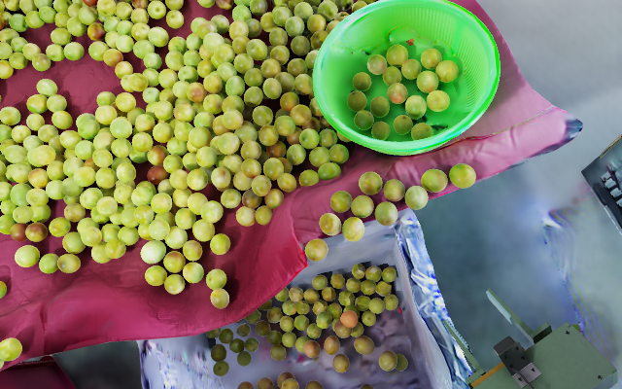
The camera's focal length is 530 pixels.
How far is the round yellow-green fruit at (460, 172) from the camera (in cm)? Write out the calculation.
Actual size ≈ 3.7 cm
Endpoints: (456, 164), (468, 187)
Apparent size = √((468 − 456)² + (187 − 164)²) = 26 px
Depth = focal length × actual size / apparent size = 530 × 3.7 / 26 = 75.4 cm
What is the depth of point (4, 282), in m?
0.915
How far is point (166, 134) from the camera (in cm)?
90.5
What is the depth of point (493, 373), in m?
0.617
